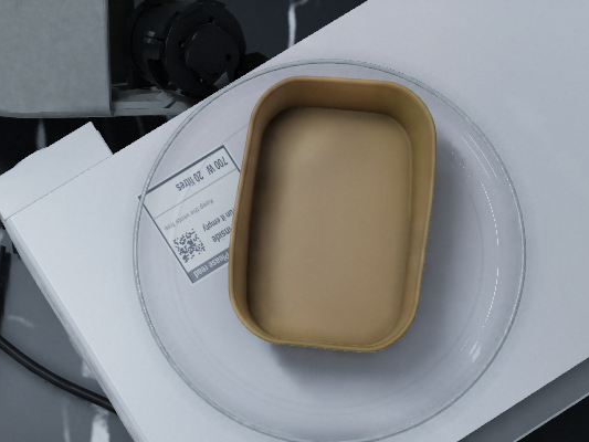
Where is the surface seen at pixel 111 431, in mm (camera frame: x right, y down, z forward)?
(-135, 155, 1587)

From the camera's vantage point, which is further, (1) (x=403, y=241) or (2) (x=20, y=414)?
(2) (x=20, y=414)

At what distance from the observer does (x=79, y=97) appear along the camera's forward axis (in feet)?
4.703

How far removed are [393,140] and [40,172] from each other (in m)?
0.224

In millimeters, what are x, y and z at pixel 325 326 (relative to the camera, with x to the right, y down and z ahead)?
(19, 65, 1332)

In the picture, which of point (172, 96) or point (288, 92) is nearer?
point (288, 92)

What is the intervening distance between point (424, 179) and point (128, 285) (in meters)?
0.197

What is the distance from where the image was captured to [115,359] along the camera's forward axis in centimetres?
133.8

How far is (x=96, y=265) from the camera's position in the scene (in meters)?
1.349

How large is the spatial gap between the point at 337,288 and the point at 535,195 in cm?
14.2

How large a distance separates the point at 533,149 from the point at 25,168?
1.055 feet

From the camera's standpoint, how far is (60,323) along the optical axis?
1600 millimetres

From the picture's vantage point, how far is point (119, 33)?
149.2cm

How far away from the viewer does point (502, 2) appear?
1.391 metres

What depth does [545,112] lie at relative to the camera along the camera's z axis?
54.23 inches

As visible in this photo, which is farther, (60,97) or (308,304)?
(60,97)

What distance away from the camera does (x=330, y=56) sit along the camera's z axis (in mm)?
1380
